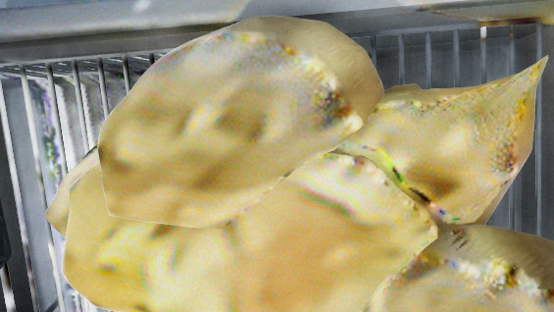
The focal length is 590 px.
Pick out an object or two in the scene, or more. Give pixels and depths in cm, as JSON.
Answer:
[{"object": "pointed golden food", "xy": [442, 151], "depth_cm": 18.8}]

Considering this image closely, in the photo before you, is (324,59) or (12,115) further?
(12,115)

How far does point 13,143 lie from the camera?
0.27 m

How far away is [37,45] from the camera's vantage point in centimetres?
21.6

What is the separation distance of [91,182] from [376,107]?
95mm

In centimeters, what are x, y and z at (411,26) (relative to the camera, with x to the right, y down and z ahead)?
(5.2, -5.0, 22.6)

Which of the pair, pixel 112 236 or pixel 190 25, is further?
pixel 190 25

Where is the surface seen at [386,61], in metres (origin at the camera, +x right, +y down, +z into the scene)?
(0.049, -0.042, 0.261)

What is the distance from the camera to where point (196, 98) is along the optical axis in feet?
0.58

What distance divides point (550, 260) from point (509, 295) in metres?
0.02

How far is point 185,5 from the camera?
0.21 m

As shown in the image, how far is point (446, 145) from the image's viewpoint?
18.8cm

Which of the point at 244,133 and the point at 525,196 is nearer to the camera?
the point at 244,133

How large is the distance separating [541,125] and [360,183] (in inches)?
3.84

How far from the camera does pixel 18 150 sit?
270 millimetres

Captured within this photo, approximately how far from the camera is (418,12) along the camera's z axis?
0.693 ft

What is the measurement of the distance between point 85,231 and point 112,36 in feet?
0.24

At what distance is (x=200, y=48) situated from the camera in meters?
0.18
